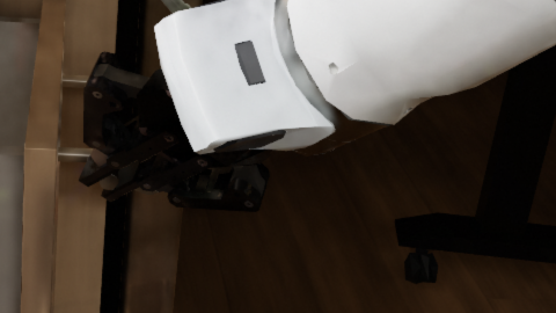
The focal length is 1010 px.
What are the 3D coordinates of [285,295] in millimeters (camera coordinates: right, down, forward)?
(13, 233, 1711)

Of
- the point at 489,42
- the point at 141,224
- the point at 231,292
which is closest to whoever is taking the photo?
the point at 489,42

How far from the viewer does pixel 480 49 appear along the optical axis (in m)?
0.413

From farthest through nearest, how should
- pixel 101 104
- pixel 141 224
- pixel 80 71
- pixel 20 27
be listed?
pixel 141 224
pixel 80 71
pixel 20 27
pixel 101 104

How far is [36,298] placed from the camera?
1.965 ft

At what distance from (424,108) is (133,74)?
2054mm

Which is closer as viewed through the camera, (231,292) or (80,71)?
(80,71)

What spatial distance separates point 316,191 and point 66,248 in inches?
46.46

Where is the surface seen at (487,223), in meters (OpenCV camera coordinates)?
(0.356, 0.113, 1.736)

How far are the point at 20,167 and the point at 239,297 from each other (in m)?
1.129

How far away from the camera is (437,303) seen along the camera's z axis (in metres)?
1.747

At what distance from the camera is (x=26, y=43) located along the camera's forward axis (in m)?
0.798

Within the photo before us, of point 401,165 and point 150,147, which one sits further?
point 401,165

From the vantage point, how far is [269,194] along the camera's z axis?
2034 millimetres

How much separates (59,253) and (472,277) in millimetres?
1076

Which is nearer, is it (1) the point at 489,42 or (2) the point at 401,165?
(1) the point at 489,42

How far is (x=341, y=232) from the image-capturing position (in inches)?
75.95

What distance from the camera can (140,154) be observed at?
1.898ft

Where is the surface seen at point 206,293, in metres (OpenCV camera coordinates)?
(-0.119, 0.228, 1.685)

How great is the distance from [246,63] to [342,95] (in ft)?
0.150

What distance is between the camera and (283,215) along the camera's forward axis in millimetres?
1963

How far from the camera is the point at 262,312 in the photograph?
1.657 meters

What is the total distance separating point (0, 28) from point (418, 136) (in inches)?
66.77
